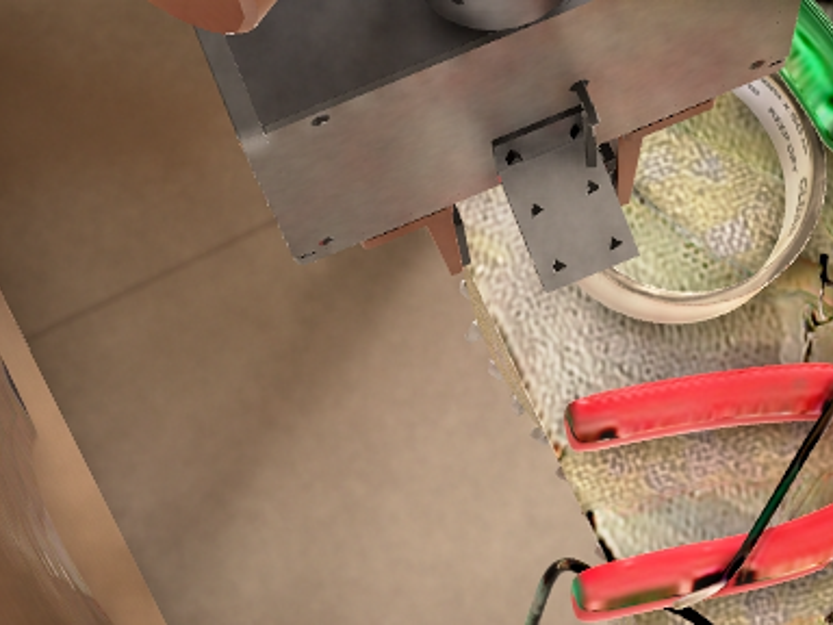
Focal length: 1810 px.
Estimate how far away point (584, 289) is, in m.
0.604
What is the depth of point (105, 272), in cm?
143.6
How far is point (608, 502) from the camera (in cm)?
59.6
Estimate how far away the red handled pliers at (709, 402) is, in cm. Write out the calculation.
True span ≈ 1.8 cm
Endpoints: (706, 373), (713, 428)
Span in pixels = √((713 − 706)² + (428 − 373)²) = 55 px
Distance from the camera = focal length × true span / span in pixels = 1810 × 1.8 / 55 = 59.2 cm
